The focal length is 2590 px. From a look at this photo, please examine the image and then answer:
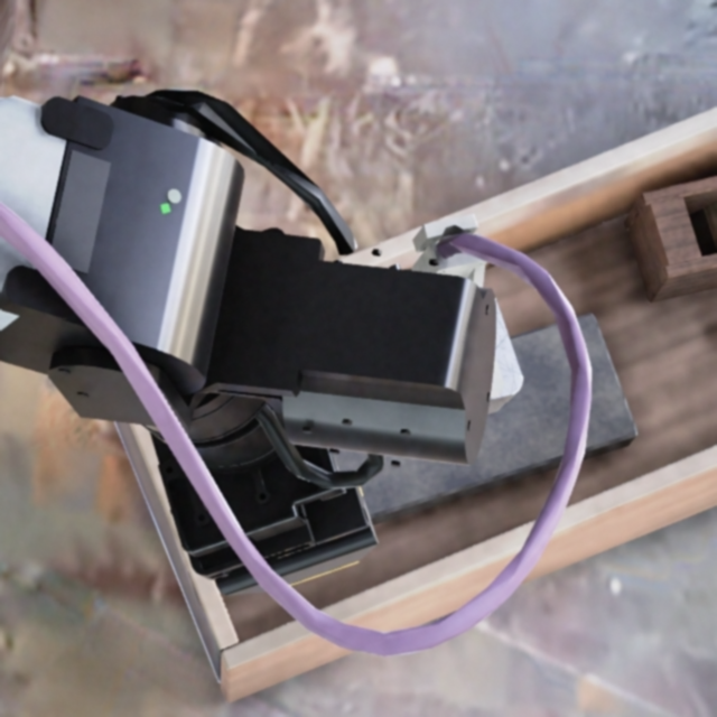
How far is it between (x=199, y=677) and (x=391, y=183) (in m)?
0.239

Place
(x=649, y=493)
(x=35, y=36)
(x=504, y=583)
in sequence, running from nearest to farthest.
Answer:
(x=504, y=583)
(x=649, y=493)
(x=35, y=36)

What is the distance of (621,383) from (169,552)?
0.212m

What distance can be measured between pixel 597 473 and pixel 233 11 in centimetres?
26.8

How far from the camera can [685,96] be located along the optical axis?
1.187m

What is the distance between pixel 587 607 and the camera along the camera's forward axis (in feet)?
3.656

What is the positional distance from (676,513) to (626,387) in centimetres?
6.2

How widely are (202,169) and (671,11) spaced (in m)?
0.497

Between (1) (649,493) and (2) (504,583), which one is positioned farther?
(1) (649,493)

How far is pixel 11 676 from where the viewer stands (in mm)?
1082

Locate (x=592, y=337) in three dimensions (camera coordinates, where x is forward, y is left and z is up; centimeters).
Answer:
(111.8, -10.1, 0.9)

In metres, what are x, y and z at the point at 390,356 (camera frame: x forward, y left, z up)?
(0.778, -0.010, 0.001)

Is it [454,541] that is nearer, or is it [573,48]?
[454,541]

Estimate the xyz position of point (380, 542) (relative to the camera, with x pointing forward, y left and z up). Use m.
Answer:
(1.105, -0.009, -0.079)

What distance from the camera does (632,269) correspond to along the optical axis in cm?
115.0

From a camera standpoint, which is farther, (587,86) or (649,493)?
(587,86)

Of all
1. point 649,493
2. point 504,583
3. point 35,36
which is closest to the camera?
point 504,583

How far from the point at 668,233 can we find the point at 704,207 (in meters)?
0.038

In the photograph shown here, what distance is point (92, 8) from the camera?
117.0cm

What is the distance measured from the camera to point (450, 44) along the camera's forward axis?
1.182 m

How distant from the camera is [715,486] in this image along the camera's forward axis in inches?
43.13

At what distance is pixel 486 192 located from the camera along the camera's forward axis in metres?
1.164

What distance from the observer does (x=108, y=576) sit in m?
1.098
